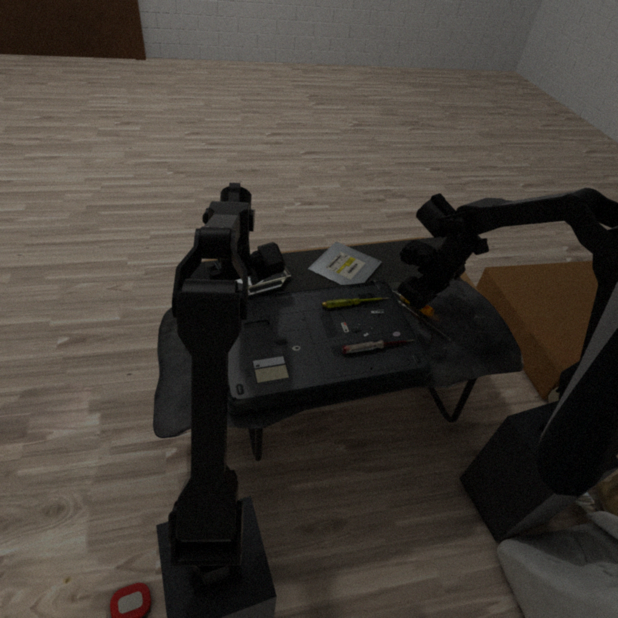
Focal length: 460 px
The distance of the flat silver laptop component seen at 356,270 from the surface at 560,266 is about 31.4 in.
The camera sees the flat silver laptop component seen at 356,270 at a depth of 42.1 in.
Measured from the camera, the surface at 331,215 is 68.7 in away.
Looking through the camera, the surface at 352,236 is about 65.3 in away.
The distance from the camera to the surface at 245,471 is 39.4 in.
